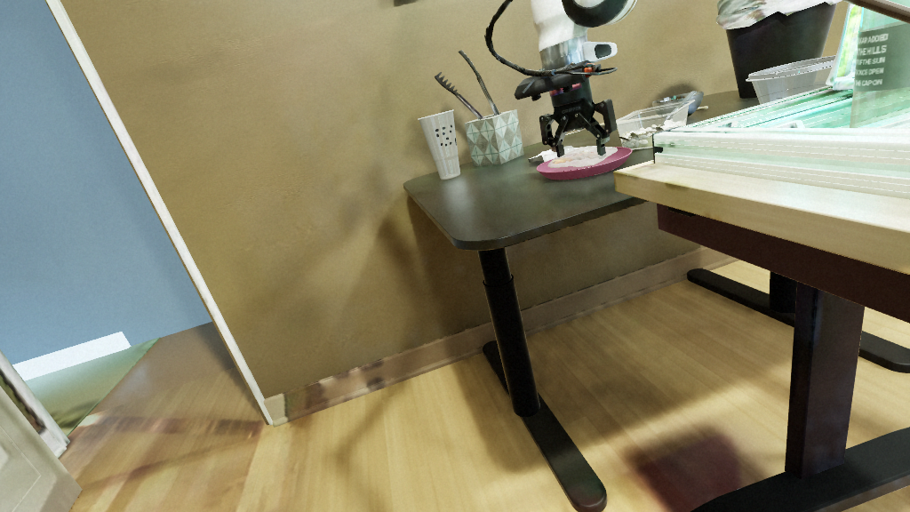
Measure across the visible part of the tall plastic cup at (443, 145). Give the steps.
Actual size ~ 17.1 cm
Edges: (435, 113), (452, 177)
Apparent size = sqrt((452 - 435)**2 + (177 - 113)**2) = 66 px
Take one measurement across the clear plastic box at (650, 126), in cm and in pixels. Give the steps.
Actual size ~ 16.0 cm
Edges: (619, 133), (686, 120)
Apparent size = sqrt((686 - 619)**2 + (133 - 120)**2) = 68 px
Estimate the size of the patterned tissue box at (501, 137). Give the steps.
Actual size ~ 15.5 cm
Edges: (468, 144), (520, 134)
Apparent size = sqrt((520 - 468)**2 + (144 - 134)**2) = 53 px
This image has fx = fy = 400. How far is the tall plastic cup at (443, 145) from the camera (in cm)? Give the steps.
Distance from the camera = focal length * actual size / apparent size = 400 * 17.1 / 66 = 103.6 cm
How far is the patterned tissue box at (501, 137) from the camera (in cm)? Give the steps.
Distance from the camera = focal length * actual size / apparent size = 400 * 15.5 / 53 = 117.0 cm
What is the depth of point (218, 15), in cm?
105.0
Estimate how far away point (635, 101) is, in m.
1.398
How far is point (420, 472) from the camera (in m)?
1.079
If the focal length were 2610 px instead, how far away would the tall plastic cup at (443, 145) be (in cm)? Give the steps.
Distance from the camera = focal length * actual size / apparent size = 2610 * 17.1 / 66 = 676.2 cm
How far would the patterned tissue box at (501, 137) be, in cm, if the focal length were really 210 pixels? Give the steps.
Distance from the camera = focal length * actual size / apparent size = 210 * 15.5 / 53 = 61.4 cm
